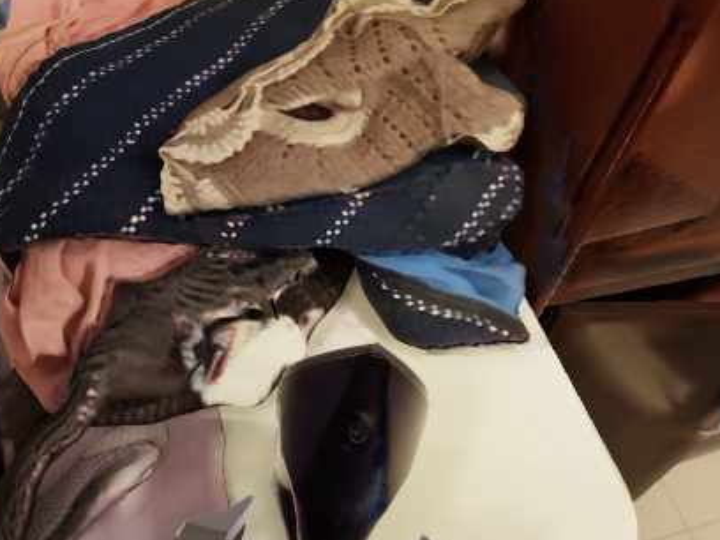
> How far back from the lens is the black iron @ (322,435)? Use cm.
40.4
> Let me know the depth of the salmon pink cloth @ (87,269). Use cm.
55.0
> What distance is the surface at (166,175) from the camera at? Use cm.
55.7
> How distant is the salmon pink cloth @ (87,269) from the surface at (466,516)? Use cm.
34.9
> how far is it the surface at (166,175) to the black iron @ (322,435)
Use cm.
25.3
> Is the gap between the camera and the surface at (401,426) smaller than 80cm? True or false?
true
> Does the surface at (466,516) appear deeper in the image than the surface at (597,313)? True or false?
false
